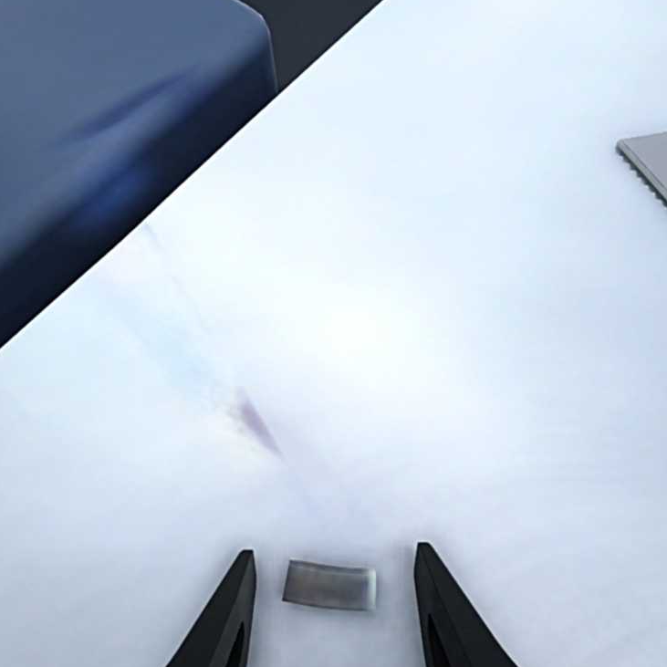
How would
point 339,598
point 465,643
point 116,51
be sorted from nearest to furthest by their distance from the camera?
point 465,643 < point 339,598 < point 116,51

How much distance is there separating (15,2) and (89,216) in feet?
0.511

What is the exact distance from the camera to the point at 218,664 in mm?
74

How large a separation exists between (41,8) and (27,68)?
0.051m

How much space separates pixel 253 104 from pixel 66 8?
0.122 m

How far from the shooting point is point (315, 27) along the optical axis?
4.026ft

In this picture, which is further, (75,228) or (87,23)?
(87,23)

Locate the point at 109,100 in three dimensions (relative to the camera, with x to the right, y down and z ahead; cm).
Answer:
(-12.6, -13.0, 20.6)

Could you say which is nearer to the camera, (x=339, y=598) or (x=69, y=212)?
(x=339, y=598)

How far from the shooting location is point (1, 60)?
213 millimetres

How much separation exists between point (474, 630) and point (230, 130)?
283 mm

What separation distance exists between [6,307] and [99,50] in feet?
0.521

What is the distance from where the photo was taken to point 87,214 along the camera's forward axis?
204 mm

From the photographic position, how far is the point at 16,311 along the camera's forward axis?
0.204 m

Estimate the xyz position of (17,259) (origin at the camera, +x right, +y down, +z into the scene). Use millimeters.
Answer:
(-160, -38, 188)

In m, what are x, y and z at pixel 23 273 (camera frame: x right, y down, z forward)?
(-0.162, -0.032, 0.194)

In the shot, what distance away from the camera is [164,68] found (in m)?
0.214

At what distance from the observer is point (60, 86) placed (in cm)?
20.8

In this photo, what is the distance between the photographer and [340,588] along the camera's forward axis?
0.103 meters

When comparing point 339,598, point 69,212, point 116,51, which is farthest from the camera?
point 116,51

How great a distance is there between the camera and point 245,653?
0.310 ft

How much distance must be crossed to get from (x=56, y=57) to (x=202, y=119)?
0.087 m

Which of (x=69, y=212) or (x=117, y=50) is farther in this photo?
(x=117, y=50)
